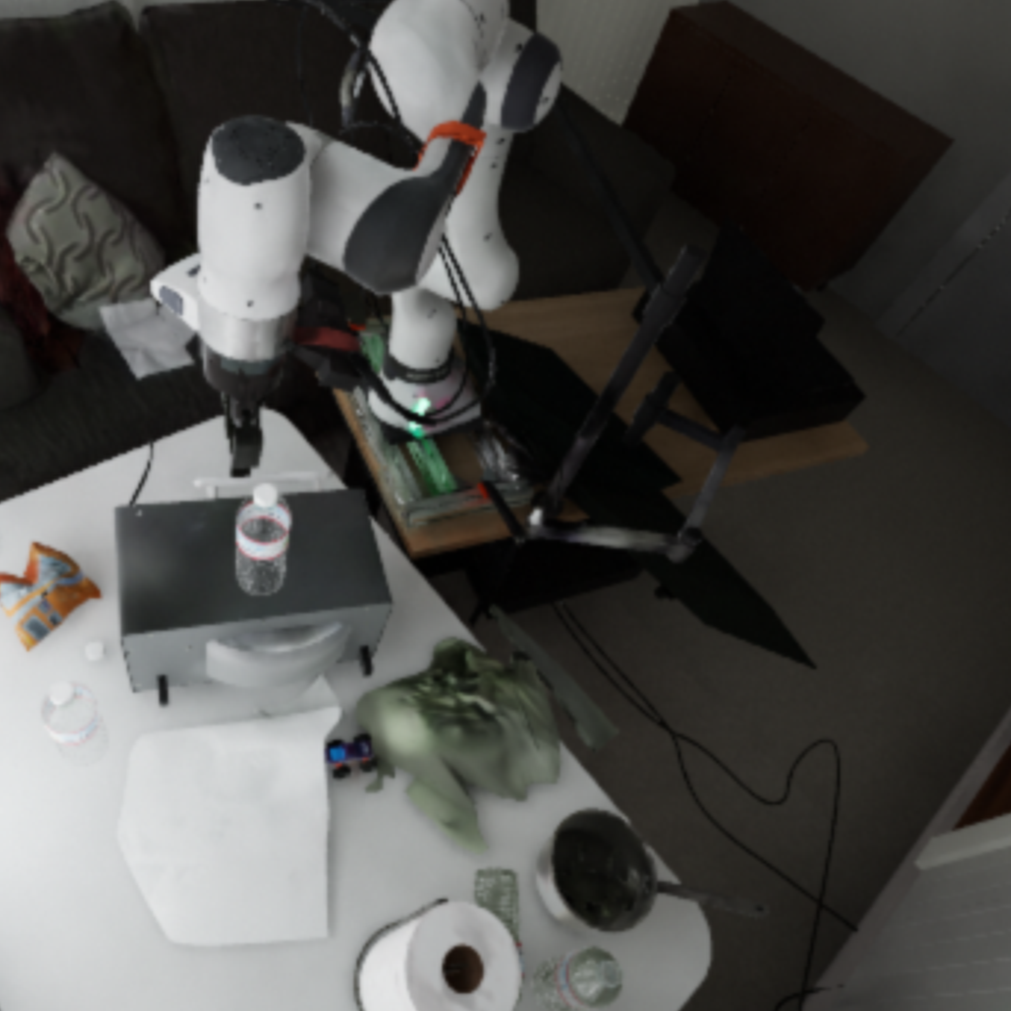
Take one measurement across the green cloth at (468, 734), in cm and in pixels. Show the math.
Physical size ≈ 24.6 cm
Edges: (416, 675), (525, 798)
Size in pixels = √((525 - 416)² + (798 - 675)²) = 164 px
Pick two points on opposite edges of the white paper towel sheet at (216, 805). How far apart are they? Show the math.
Physical size ≈ 27.5 cm
Edges: (124, 797), (326, 816)
Size in pixels = √((326 - 124)² + (816 - 797)²) = 203 px
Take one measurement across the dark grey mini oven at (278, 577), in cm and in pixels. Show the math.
Physical size ≈ 35.4 cm
Edges: (117, 601), (382, 563)
Size in pixels = √((382 - 117)² + (601 - 563)²) = 268 px
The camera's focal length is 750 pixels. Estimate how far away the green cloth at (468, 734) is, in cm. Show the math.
Distance = focal length · physical size / size in pixels = 750 · 24.6 / 164 = 112.5 cm
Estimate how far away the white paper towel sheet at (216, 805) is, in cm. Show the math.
Distance = focal length · physical size / size in pixels = 750 · 27.5 / 203 = 101.6 cm
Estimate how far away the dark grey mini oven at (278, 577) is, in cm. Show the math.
Distance = focal length · physical size / size in pixels = 750 · 35.4 / 268 = 99.1 cm
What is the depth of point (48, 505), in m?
1.252
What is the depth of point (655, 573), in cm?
141.1
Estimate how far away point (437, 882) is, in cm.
104.1
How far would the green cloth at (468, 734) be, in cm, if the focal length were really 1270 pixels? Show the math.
Distance = focal length · physical size / size in pixels = 1270 · 24.6 / 164 = 190.5 cm
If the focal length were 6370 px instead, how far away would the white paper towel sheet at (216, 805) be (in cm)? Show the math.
Distance = focal length · physical size / size in pixels = 6370 · 27.5 / 203 = 862.9 cm
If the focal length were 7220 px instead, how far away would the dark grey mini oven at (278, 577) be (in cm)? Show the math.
Distance = focal length · physical size / size in pixels = 7220 · 35.4 / 268 = 953.7 cm
